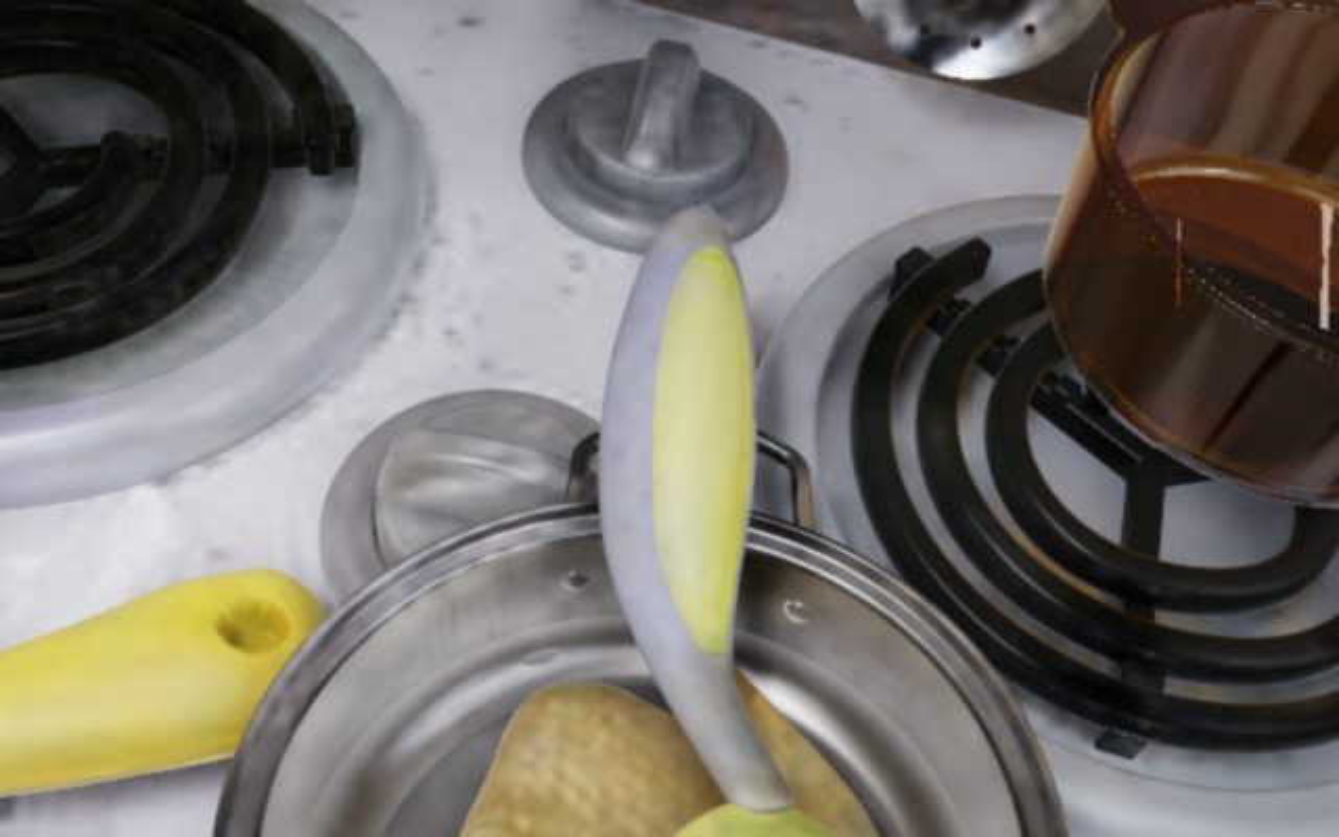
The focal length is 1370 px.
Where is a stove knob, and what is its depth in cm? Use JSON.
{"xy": [649, 143], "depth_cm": 25.5}
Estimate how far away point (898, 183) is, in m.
0.281
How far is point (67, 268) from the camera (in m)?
0.221
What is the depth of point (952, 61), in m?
0.267
